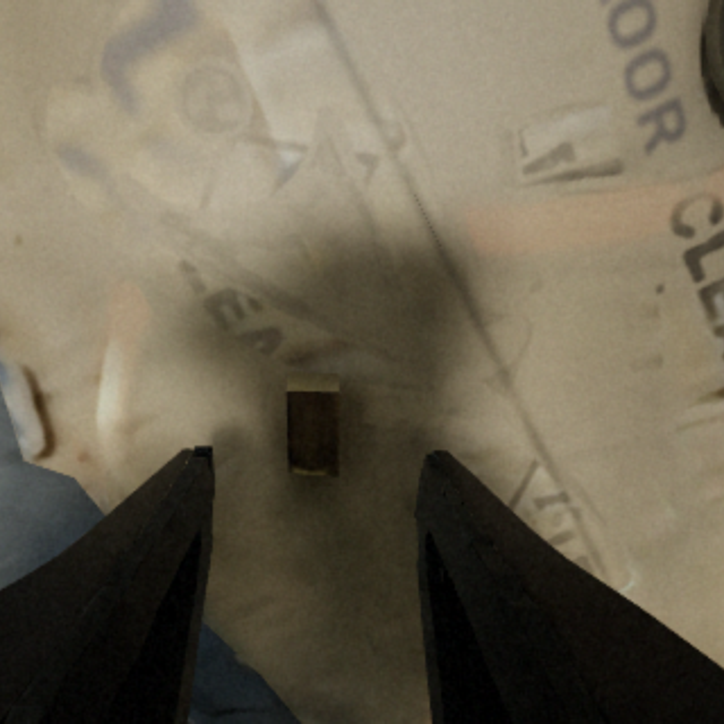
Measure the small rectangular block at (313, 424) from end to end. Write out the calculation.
Physical span ≈ 2.1 cm
Edge pixels: (313, 373), (313, 474)
Span in pixels = 474 − 373 = 101 px
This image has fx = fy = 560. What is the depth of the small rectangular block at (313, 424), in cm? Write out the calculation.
Depth = focal length × physical span / span in pixels = 560 × 2.1 / 101 = 11.6 cm
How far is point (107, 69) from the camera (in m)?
0.103
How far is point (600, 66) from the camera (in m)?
0.102
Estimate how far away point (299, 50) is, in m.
0.102
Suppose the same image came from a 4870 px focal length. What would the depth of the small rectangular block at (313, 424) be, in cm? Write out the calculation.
Depth = focal length × physical span / span in pixels = 4870 × 2.1 / 101 = 101.3 cm
